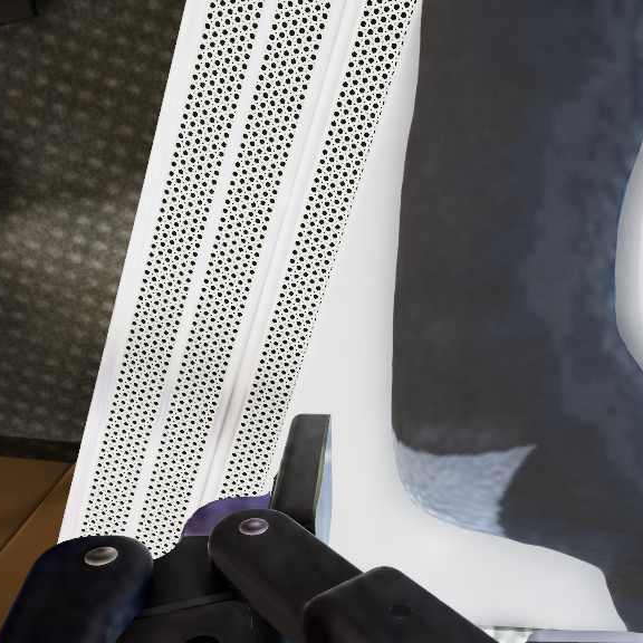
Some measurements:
Depth aside, aligning with point (418, 118) needs a move of 25mm to the left and 53mm up.
The distance separating the dark sock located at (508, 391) from the fingertips is 96mm.
From the end effector fingertips to point (159, 286) it is 332mm.
